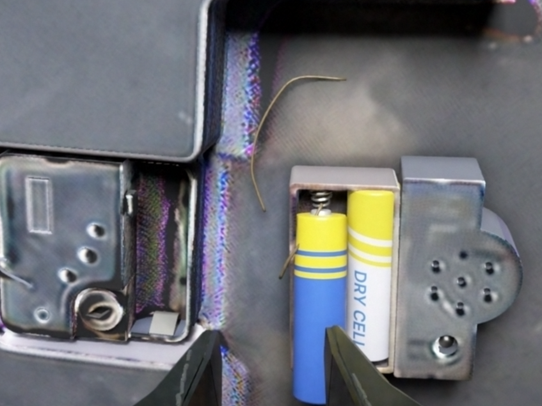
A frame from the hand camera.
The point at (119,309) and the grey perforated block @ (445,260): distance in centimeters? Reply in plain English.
Straight-line distance, the point at (119,309) to the grey perforated block @ (445,260): 8.9 cm.

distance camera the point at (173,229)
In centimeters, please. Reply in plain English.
Looking through the camera, the point at (173,229) is about 20.7 cm away.

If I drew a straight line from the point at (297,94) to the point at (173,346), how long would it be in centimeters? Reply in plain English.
The distance from the point at (297,94) to the point at (173,346) is 8.0 cm.

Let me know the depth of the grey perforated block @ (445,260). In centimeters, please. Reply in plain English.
From where the picture was taken, the grey perforated block @ (445,260) is about 18.7 cm away.

